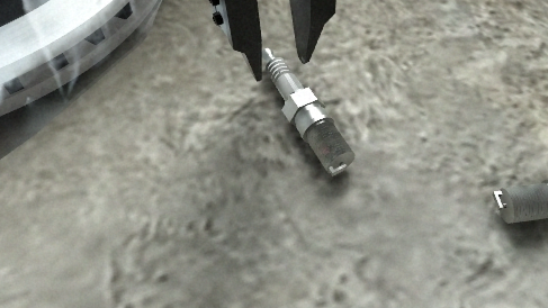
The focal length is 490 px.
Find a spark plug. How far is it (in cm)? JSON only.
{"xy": [310, 123], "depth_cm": 20.7}
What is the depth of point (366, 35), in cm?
26.5
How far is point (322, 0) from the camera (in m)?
0.202
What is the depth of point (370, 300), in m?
0.176
